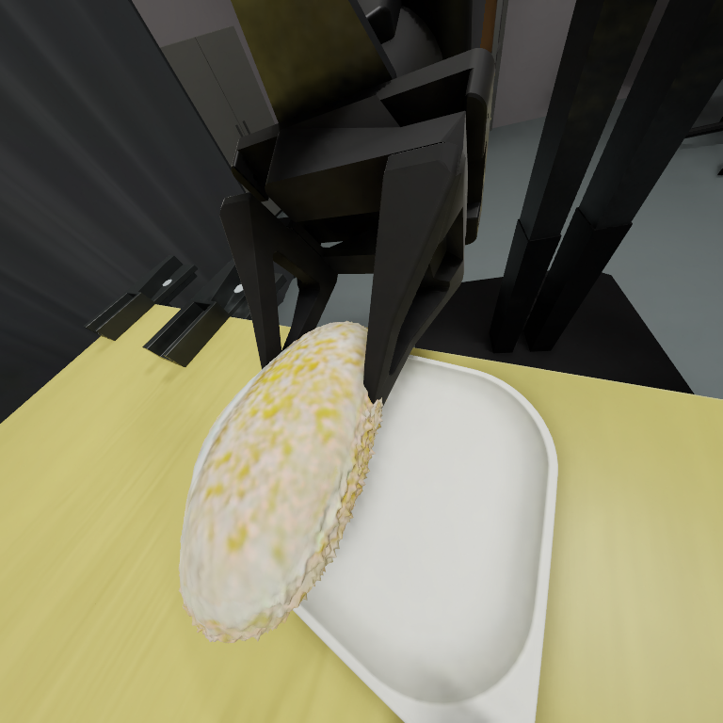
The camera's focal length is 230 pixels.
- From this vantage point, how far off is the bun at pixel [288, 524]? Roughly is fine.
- 6 cm
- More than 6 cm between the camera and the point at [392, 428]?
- yes
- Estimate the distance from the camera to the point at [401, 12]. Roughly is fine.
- 8 cm
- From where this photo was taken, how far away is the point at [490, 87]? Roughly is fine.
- 6 cm
